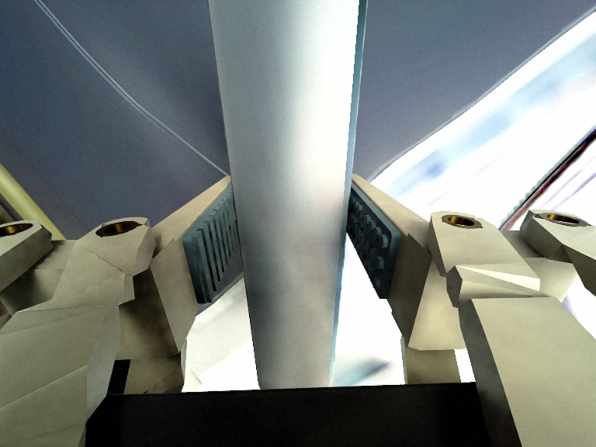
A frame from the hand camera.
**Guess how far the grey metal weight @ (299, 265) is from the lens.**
9.1 centimeters

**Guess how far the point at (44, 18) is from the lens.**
18.9 centimeters

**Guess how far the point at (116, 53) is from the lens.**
18.7 centimeters

